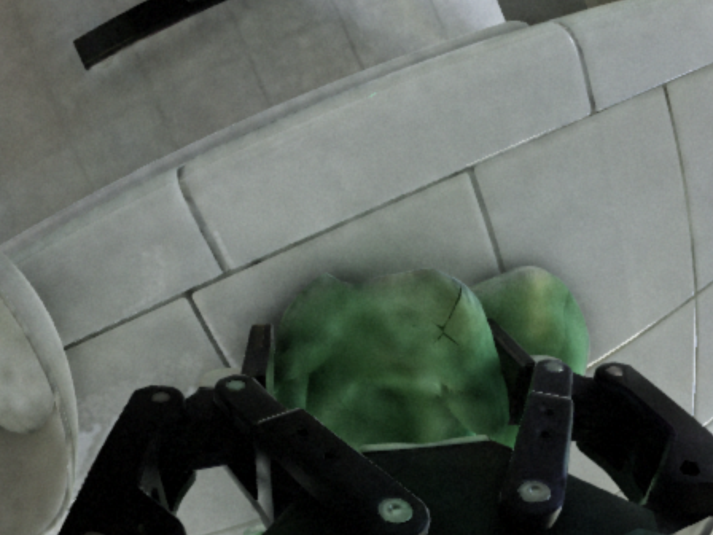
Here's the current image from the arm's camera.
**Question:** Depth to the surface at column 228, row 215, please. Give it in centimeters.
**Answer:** 15.2 centimeters

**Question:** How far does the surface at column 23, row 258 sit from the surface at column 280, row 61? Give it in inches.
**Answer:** 37.3 inches

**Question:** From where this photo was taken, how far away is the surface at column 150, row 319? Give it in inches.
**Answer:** 6.3 inches

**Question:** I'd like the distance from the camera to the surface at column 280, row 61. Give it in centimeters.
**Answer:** 97.4 centimeters

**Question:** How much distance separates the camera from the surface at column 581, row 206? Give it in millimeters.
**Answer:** 183 millimeters

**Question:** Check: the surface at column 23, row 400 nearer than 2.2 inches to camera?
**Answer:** No

